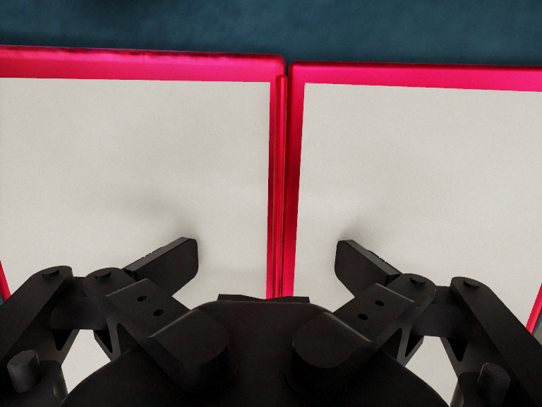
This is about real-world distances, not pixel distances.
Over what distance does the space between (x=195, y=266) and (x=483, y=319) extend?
118 mm

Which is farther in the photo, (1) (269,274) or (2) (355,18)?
(1) (269,274)

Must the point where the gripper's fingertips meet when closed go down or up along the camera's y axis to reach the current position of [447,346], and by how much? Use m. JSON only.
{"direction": "down", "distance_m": 0.029}

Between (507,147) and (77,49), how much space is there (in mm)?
202

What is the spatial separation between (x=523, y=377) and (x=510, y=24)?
5.57 inches

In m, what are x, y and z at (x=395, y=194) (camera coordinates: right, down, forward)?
(0.064, -0.004, 0.127)

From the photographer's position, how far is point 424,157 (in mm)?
121

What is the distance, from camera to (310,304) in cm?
8.0

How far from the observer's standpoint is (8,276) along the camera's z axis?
134 millimetres

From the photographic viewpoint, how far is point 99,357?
152 mm

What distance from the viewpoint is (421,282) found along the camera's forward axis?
0.090m

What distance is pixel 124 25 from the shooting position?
0.111 m

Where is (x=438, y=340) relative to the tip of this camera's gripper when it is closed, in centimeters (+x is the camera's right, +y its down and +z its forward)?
(10.6, 6.1, 0.2)

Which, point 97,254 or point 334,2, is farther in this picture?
point 97,254

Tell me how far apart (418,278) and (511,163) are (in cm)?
8.5

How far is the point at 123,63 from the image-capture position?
10.8 cm

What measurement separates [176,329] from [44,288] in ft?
0.192

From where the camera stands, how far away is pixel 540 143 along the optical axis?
120 millimetres

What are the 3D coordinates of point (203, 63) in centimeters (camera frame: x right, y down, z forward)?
(-3.0, -6.1, 10.9)

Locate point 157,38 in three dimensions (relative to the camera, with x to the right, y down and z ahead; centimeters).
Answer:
(-5.1, -7.5, 11.3)

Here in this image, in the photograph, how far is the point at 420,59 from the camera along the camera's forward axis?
11.6cm

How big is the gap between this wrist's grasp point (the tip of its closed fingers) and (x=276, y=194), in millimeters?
40

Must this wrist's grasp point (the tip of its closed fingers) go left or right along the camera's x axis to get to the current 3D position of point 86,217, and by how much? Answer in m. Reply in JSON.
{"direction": "left", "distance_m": 0.092}

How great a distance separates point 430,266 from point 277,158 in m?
0.105
